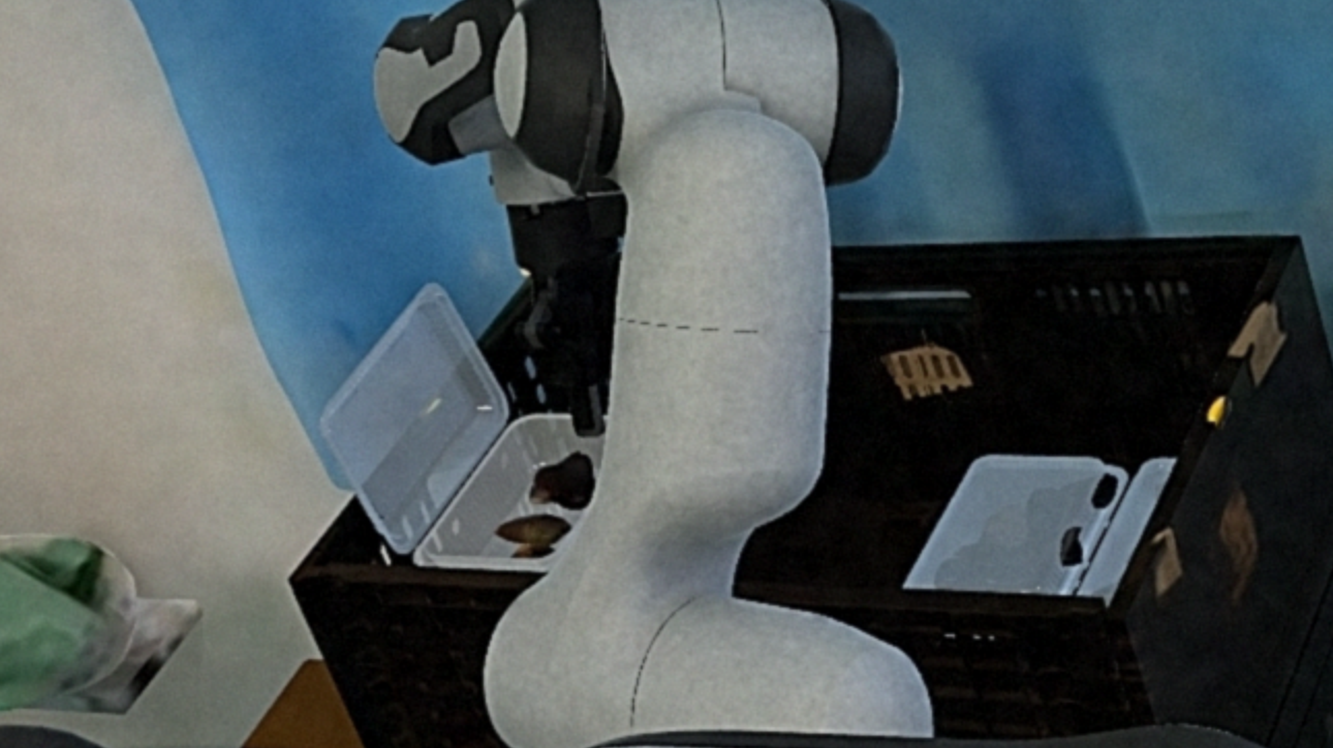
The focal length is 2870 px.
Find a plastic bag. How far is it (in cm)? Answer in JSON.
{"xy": [21, 651], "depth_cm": 275.9}
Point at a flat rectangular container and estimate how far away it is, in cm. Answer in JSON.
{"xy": [1017, 511], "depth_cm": 200.2}
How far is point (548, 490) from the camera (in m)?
2.017
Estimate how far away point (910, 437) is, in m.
2.119
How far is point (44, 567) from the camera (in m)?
2.828
